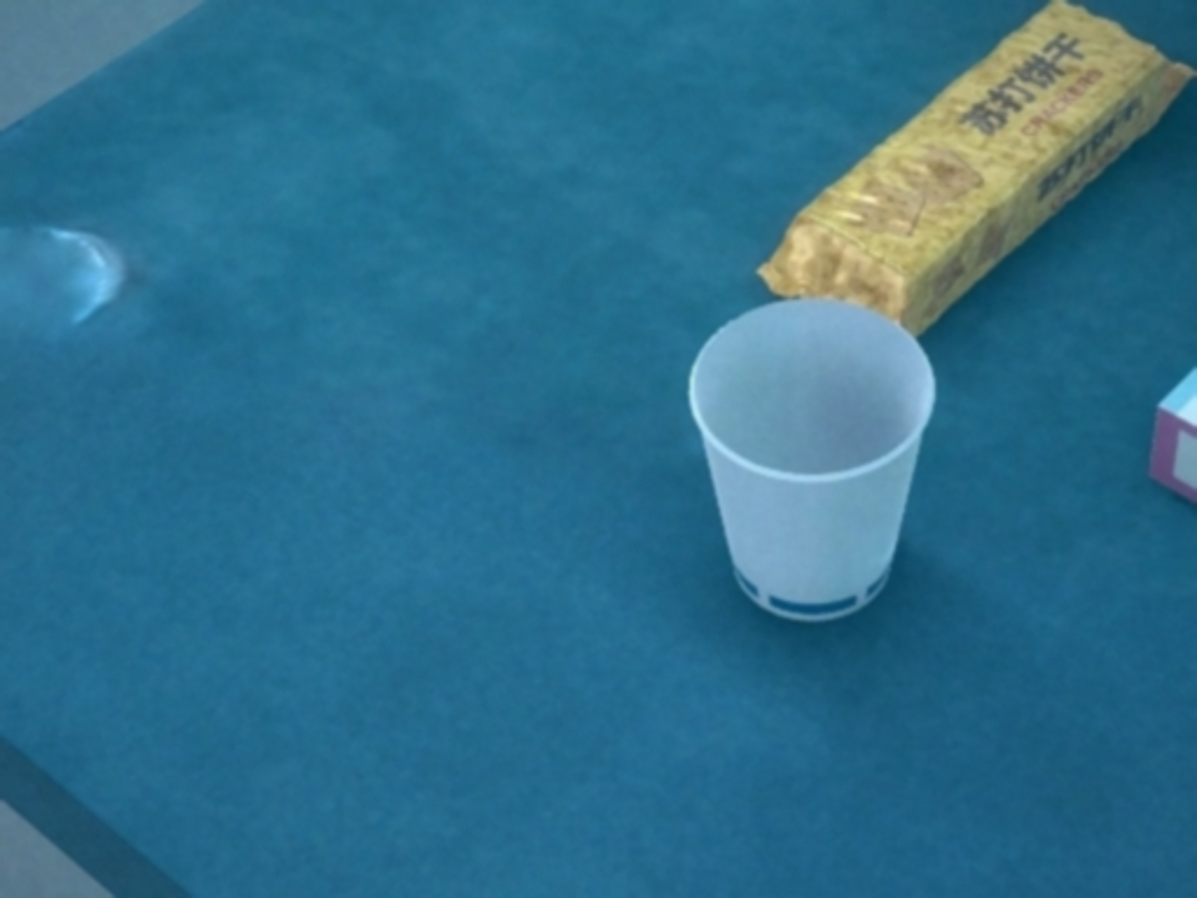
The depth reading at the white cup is 104 centimetres.
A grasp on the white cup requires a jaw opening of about 7 centimetres.
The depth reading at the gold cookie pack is 113 centimetres.
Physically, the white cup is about 11 centimetres in length.
